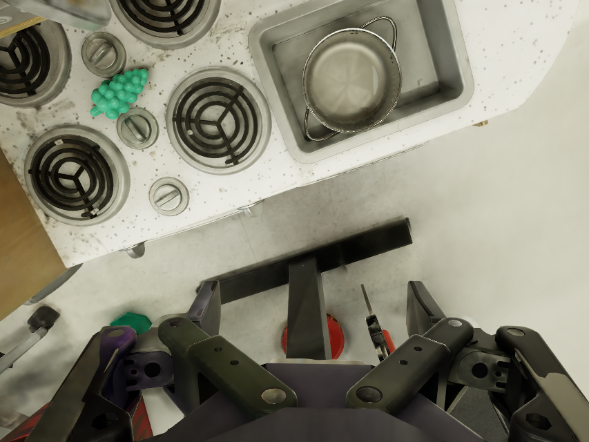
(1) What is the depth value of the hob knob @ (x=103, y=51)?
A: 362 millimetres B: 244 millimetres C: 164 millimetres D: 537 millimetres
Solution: D
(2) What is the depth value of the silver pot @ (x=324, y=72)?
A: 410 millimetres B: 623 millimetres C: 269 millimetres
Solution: B
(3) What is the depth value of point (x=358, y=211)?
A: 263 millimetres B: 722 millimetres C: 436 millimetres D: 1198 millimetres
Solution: D
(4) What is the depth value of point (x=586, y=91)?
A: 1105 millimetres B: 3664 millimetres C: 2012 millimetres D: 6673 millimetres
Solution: A
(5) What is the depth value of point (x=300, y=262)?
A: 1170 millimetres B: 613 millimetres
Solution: A
